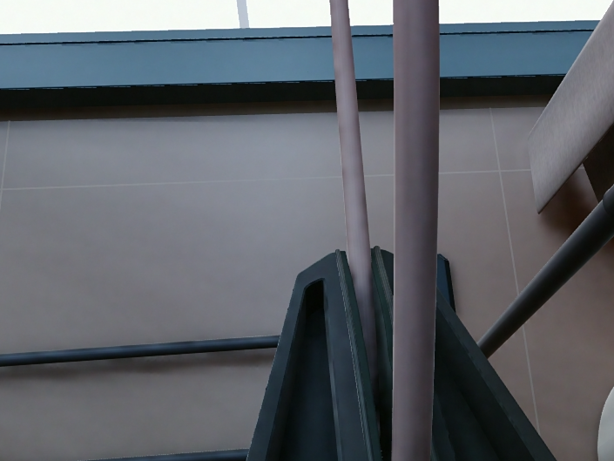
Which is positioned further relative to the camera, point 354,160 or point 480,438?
point 354,160

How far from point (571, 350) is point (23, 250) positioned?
815 mm

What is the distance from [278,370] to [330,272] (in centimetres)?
2.6

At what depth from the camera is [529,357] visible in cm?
107.0

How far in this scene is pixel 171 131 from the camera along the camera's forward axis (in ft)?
3.94

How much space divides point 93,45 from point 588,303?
33.40 inches

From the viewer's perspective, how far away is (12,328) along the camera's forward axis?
42.67 inches

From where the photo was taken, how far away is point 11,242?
1.13 metres

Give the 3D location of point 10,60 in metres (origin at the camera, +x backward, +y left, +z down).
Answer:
(-1.175, 0.458, -0.262)

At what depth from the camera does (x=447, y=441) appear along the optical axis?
0.08m

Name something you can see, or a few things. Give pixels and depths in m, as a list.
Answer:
- wire hanger (410, 294): 0.063 m

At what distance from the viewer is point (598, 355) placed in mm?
1071

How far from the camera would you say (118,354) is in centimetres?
103.4

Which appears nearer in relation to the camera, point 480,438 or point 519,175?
point 480,438

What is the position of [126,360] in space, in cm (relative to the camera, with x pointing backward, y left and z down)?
(-106.7, 25.4, 18.3)

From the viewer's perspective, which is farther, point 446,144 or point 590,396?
point 446,144

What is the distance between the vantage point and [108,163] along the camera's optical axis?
1180 millimetres

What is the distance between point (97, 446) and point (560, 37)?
0.93 m
